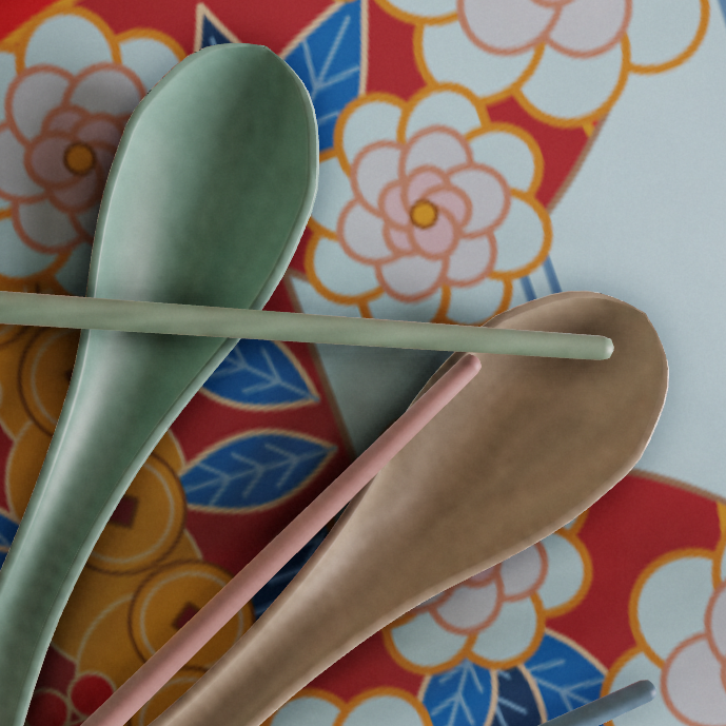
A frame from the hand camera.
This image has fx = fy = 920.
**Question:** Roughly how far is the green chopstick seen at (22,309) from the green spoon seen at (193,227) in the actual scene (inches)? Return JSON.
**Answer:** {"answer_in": 1.4}

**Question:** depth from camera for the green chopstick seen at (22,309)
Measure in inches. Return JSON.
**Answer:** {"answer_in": 5.7}

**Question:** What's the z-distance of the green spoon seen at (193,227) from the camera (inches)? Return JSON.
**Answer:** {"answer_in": 6.6}

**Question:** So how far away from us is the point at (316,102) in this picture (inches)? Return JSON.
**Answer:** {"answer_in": 6.8}

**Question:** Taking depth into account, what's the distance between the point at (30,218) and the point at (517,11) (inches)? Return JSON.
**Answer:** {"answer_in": 3.9}

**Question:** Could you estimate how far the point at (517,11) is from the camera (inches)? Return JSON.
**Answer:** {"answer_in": 6.9}

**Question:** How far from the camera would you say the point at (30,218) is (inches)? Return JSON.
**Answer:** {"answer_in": 6.6}

